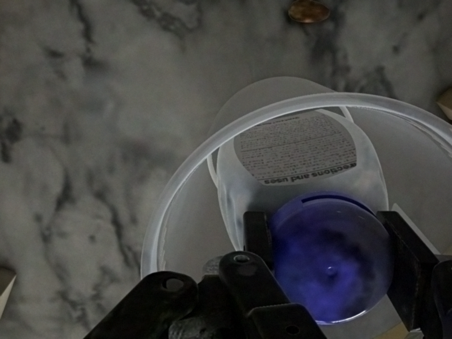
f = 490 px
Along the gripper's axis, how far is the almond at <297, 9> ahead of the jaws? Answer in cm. 11.0
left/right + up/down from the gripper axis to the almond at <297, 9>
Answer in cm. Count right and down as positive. (0.5, -7.2)
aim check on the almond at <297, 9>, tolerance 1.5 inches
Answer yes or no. no
